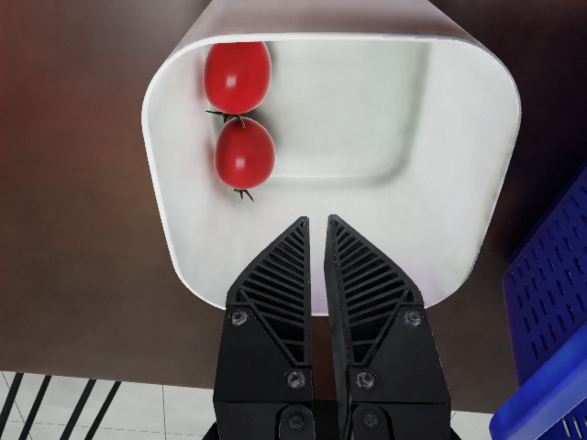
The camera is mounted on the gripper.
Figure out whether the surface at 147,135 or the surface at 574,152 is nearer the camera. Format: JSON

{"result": "surface at 147,135"}

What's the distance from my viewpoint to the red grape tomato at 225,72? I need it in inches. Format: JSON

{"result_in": 7}

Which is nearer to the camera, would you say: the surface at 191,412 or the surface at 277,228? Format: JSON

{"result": "surface at 277,228"}

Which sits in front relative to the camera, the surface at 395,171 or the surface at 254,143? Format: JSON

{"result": "surface at 254,143"}

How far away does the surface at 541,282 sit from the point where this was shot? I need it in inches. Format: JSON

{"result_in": 9}

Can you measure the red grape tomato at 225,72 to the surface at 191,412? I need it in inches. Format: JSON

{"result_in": 76}

